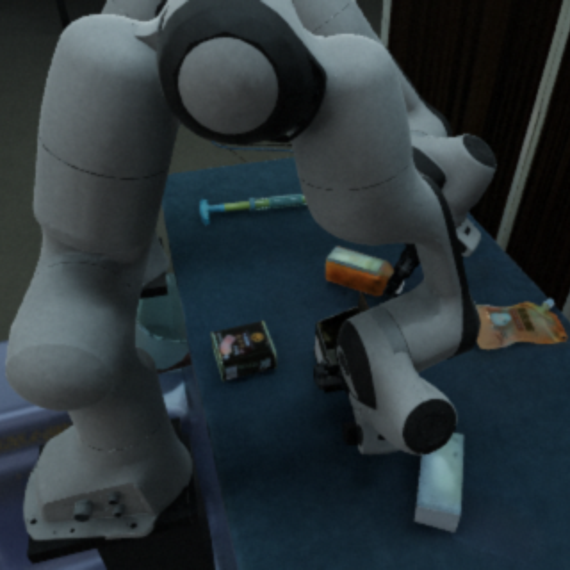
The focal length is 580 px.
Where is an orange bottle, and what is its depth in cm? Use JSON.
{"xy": [353, 269], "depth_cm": 116.3}
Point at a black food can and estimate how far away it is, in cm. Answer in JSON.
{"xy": [246, 357], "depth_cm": 98.1}
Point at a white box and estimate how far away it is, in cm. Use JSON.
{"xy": [431, 510], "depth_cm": 78.0}
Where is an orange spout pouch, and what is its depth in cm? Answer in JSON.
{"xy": [542, 326], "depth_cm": 111.1}
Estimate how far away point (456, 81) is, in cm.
198.8
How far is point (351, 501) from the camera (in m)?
0.84
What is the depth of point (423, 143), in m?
0.94
